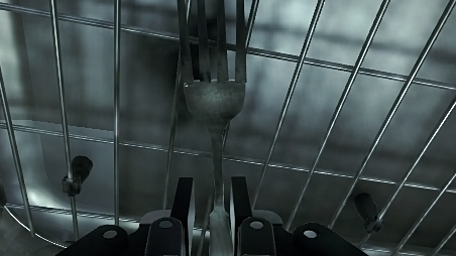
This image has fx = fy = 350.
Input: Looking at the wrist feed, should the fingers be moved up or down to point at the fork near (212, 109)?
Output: up
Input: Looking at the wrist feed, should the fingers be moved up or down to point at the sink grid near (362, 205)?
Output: down
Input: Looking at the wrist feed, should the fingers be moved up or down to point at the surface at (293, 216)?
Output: down
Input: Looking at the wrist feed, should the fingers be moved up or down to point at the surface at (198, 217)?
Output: down
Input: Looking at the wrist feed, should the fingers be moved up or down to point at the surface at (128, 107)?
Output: up
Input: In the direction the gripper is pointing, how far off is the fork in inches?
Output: 0.6
